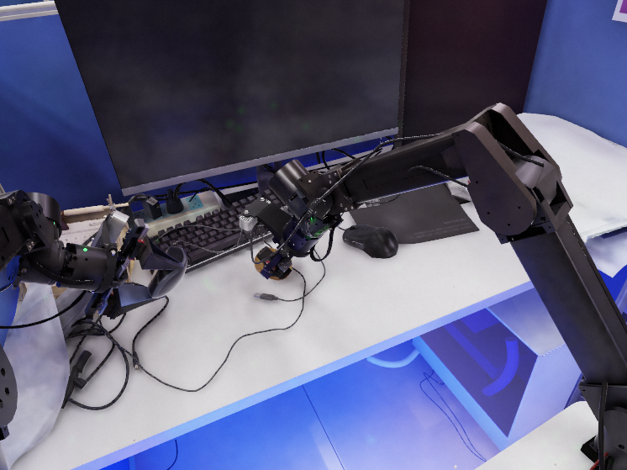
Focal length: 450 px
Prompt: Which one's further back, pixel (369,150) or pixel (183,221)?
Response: pixel (369,150)

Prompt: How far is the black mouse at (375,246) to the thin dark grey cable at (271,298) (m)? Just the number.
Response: 0.227

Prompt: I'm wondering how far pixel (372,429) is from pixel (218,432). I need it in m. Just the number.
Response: 0.482

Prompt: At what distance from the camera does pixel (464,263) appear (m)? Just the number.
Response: 0.850

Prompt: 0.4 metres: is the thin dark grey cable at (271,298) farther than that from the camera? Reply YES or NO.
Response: YES.

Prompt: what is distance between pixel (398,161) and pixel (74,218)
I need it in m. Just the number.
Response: 0.603

